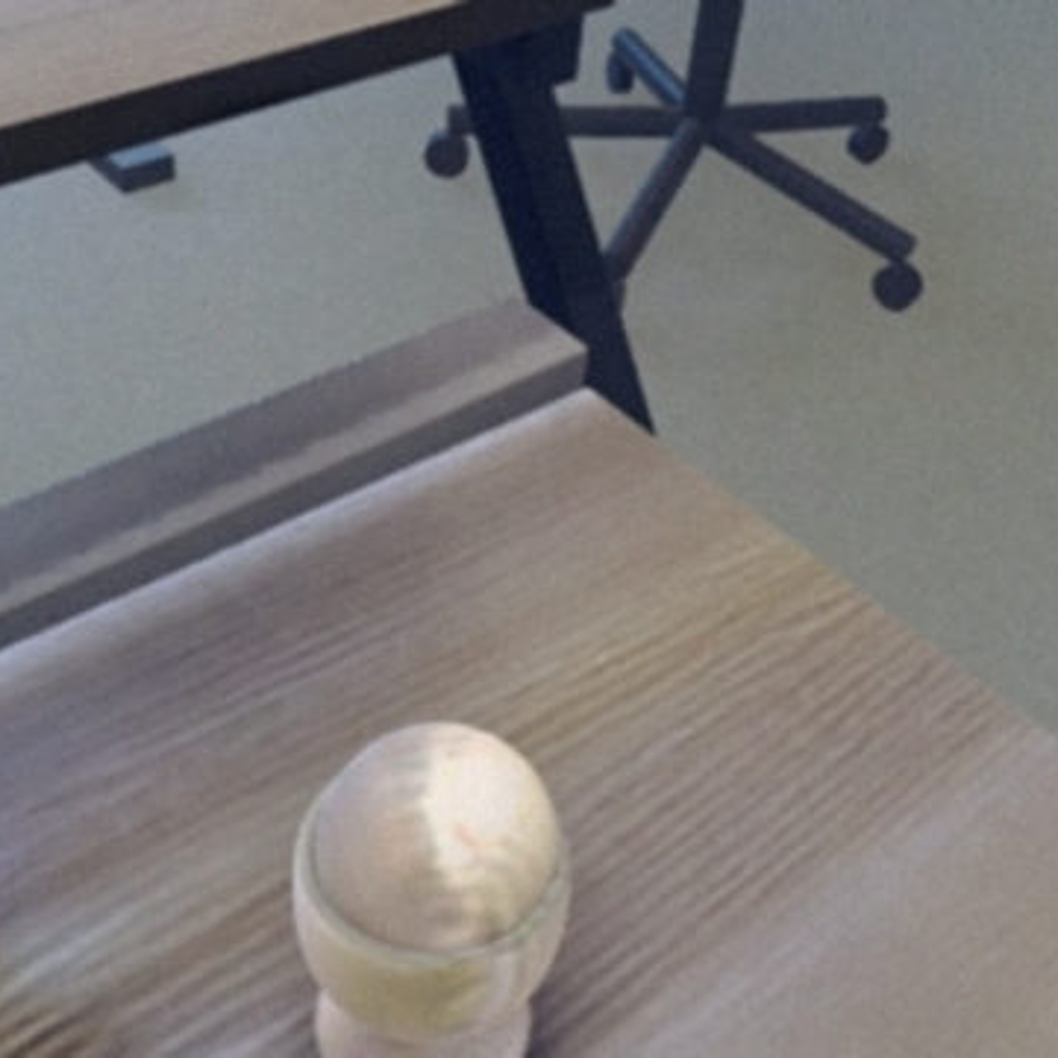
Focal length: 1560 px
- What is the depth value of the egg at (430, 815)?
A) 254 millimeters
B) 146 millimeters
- A
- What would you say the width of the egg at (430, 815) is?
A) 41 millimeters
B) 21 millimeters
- A
